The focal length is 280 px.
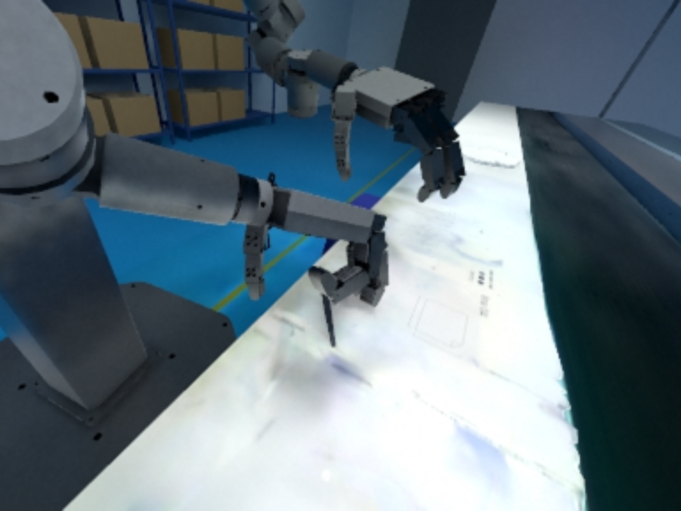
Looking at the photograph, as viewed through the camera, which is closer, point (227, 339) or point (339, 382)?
point (339, 382)

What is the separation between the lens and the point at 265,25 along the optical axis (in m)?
0.645

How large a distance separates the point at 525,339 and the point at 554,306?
4.68 inches

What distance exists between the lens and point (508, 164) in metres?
1.149

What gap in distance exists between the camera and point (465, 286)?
491 mm

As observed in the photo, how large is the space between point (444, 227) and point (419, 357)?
1.227ft

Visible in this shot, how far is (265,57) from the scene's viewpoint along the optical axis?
1.968ft

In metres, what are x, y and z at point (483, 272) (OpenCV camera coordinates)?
(0.239, 0.030, 0.535)

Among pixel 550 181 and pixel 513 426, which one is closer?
pixel 513 426

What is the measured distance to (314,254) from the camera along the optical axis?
1.724 metres

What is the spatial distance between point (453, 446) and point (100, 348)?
0.564m

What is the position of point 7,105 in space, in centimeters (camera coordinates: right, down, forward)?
(-10.9, -4.9, 7.3)

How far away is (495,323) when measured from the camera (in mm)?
431

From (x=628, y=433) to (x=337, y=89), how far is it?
51.9cm

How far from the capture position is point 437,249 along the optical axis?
1.884 feet

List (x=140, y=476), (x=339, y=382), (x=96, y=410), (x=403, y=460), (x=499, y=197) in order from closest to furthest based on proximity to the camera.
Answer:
1. (x=140, y=476)
2. (x=403, y=460)
3. (x=339, y=382)
4. (x=96, y=410)
5. (x=499, y=197)

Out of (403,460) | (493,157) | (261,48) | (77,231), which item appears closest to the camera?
(403,460)

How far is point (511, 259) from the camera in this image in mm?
588

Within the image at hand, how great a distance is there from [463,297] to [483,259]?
0.454ft

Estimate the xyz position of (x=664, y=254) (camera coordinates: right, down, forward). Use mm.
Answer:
(673, -1, 720)

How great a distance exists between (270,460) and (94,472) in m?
0.440

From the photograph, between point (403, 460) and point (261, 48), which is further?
point (261, 48)

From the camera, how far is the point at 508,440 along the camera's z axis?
0.975ft
